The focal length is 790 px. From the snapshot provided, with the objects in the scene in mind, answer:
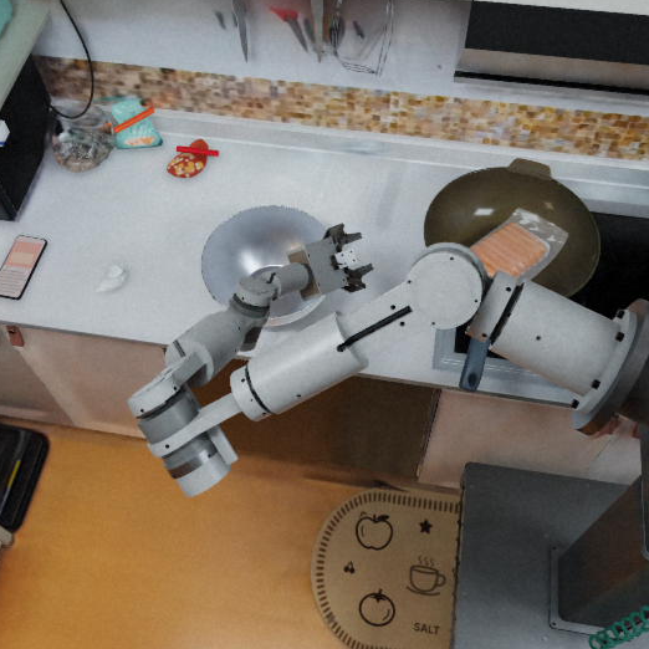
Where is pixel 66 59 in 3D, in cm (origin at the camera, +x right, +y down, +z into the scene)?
(-60.9, -62.7, 182.6)

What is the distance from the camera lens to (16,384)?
6.921 feet

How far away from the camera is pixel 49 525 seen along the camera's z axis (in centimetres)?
231.9

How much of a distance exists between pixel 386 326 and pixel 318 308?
836 millimetres

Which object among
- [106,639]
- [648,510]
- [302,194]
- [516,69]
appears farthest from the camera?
[106,639]

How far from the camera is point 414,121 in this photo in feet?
5.972

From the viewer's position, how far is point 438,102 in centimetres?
175.6

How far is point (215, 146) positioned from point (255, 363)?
1159mm

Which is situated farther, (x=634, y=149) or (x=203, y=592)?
(x=203, y=592)

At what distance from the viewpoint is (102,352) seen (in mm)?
1822

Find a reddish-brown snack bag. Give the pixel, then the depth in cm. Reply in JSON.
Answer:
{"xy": [193, 163], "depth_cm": 189.2}

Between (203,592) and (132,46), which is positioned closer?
(132,46)

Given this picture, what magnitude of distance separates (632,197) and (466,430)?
667 millimetres

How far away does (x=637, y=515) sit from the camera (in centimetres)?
130.5

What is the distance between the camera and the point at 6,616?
7.230ft

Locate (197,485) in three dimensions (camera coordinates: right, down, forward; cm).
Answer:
(-15.2, 19.1, 95.7)

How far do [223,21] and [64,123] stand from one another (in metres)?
0.508

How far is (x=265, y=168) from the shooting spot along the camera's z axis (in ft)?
6.279
